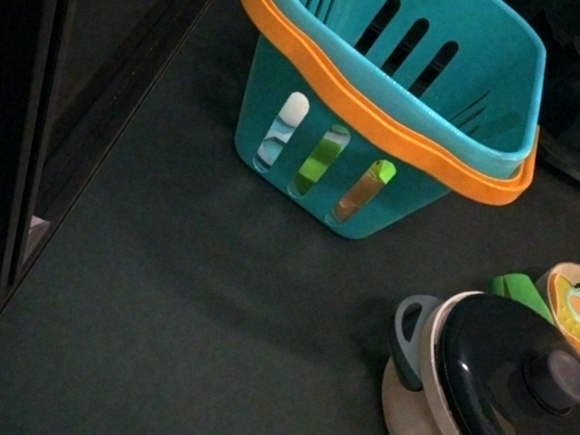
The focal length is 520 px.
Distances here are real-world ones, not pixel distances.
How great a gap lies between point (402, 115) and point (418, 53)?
0.747ft

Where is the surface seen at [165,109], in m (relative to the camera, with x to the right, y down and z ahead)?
(-0.086, -0.075, 0.358)

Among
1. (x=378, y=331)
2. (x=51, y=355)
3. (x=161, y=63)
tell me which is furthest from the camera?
(x=161, y=63)

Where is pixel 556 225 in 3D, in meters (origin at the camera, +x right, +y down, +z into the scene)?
(0.270, 0.008, 0.526)

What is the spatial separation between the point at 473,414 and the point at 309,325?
0.105m

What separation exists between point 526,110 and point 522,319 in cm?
12.8

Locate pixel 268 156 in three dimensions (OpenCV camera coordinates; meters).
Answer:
(-0.015, -0.043, 0.367)

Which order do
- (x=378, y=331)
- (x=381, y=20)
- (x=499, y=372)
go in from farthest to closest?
(x=381, y=20)
(x=378, y=331)
(x=499, y=372)

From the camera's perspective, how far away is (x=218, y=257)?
30.6 centimetres

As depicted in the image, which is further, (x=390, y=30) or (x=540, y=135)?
(x=540, y=135)

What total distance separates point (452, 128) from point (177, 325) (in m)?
0.170

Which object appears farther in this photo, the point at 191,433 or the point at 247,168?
the point at 247,168

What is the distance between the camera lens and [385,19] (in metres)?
0.630

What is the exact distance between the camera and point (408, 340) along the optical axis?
0.276 m

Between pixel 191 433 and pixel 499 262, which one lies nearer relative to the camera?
pixel 191 433

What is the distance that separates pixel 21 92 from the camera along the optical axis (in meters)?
0.130

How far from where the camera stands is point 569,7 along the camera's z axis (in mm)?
751

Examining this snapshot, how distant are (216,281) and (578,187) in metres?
0.494

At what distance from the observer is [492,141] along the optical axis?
12.79 inches

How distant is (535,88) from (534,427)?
21.2 centimetres

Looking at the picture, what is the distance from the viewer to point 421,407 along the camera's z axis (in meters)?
0.262

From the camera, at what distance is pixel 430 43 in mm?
450

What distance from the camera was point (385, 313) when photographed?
34.3cm
